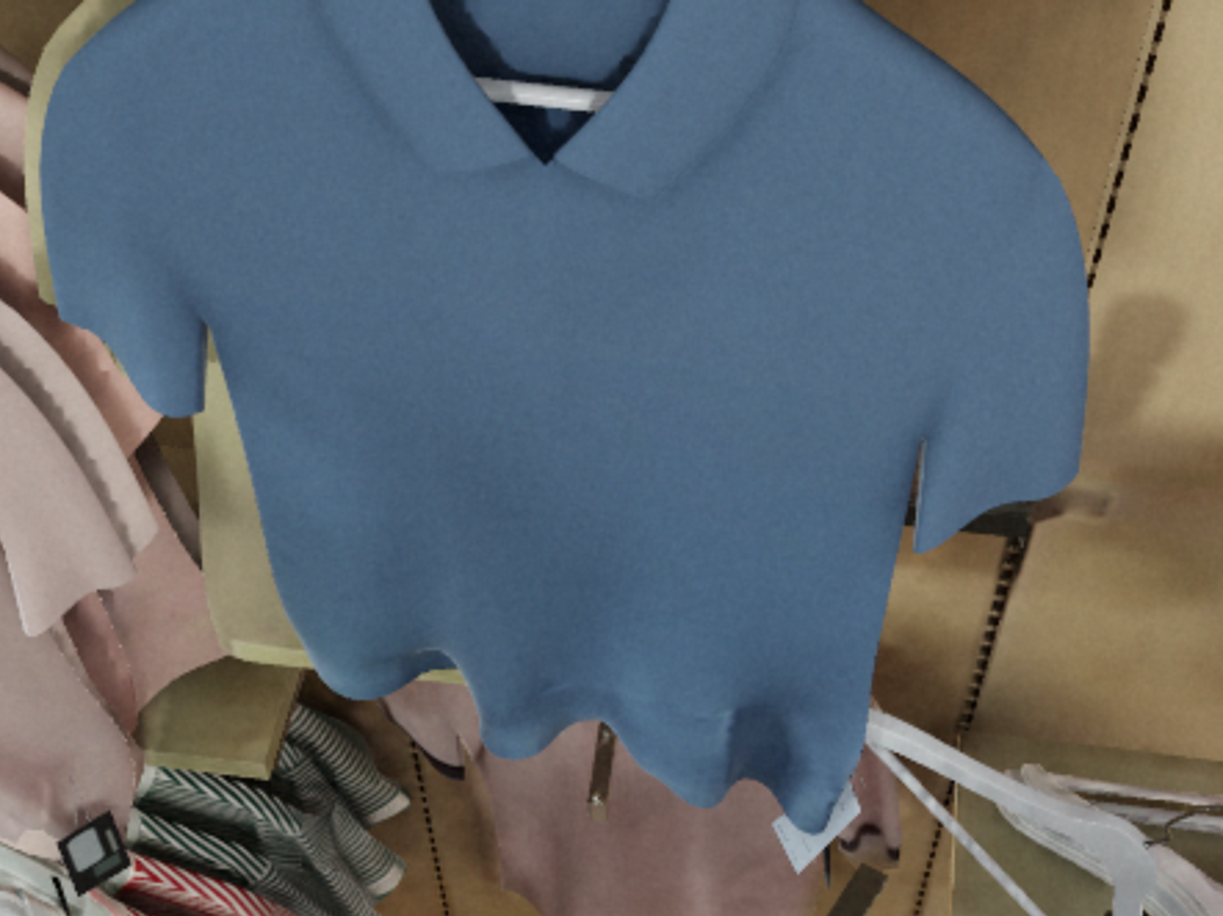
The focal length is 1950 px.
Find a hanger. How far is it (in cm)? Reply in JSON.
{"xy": [1216, 903], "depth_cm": 181.4}
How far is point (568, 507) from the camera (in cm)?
111.0
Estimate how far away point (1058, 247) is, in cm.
92.0
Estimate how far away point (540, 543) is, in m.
1.143
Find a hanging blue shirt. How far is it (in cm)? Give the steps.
Pixel: (460, 350)
Edge pixels: (41, 127), (998, 504)
Apparent size = sqrt((998 - 41)**2 + (504 - 127)**2) = 1029 px
Physical size ~ 51.5 cm
Depth = focal length * physical size / apparent size = 1950 * 51.5 / 1029 = 97.6 cm
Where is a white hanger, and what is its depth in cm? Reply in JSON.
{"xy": [1122, 842], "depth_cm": 155.6}
